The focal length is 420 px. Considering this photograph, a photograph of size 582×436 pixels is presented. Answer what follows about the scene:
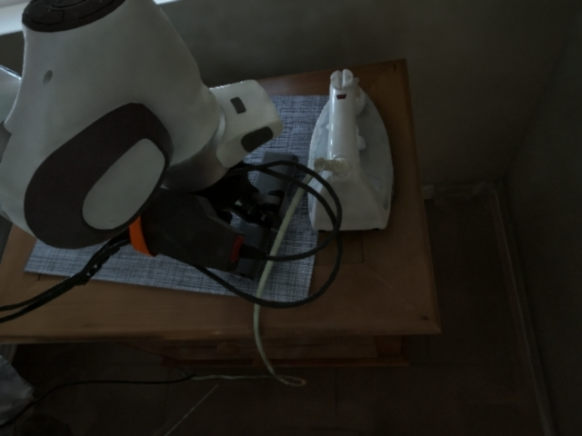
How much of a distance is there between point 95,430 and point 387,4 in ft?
4.030

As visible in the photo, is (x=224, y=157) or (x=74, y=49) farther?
(x=224, y=157)

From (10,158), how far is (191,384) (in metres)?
1.010

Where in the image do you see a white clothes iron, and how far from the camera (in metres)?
(353, 114), 0.488 metres

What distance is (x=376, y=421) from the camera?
100.3cm

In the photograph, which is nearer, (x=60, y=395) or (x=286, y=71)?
(x=286, y=71)

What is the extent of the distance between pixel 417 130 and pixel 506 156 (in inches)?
10.34

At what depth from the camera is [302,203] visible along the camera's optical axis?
59.2cm

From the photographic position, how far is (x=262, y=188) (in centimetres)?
58.4

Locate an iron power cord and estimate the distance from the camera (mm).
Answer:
[257, 340], 526 mm

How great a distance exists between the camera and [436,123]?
0.927 meters

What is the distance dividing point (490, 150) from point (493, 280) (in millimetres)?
330

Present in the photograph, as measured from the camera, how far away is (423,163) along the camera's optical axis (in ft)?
3.532

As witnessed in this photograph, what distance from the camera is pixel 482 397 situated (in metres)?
0.976

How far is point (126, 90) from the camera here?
0.272 m

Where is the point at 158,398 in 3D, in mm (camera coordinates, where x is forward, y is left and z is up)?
(1139, 356, -486)

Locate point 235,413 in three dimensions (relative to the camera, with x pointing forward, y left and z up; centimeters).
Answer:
(108.0, 14.3, -50.0)

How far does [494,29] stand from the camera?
2.304ft

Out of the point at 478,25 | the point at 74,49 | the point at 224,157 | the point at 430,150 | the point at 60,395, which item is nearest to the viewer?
the point at 74,49
